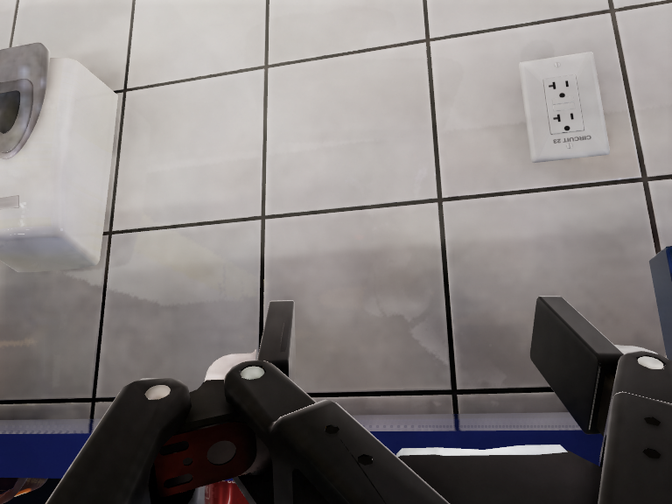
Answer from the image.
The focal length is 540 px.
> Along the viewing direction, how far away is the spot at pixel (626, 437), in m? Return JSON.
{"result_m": 0.087}
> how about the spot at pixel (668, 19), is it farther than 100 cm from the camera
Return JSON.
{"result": false}
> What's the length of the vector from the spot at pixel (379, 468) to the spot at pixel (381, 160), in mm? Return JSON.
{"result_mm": 553}
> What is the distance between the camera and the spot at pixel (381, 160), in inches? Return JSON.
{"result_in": 24.2}
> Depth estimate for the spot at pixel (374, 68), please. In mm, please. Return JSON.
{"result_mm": 647}
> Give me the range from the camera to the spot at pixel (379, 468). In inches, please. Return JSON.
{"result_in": 3.2}
